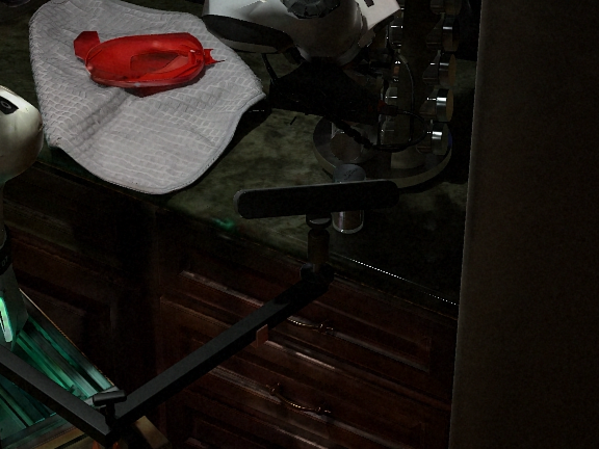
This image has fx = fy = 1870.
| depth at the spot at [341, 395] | 263 cm |
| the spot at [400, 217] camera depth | 252 cm |
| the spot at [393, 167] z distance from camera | 256 cm |
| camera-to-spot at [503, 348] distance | 216 cm |
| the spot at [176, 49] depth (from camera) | 278 cm |
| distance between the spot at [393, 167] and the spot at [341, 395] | 33 cm |
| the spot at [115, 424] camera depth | 188 cm |
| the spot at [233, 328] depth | 198 cm |
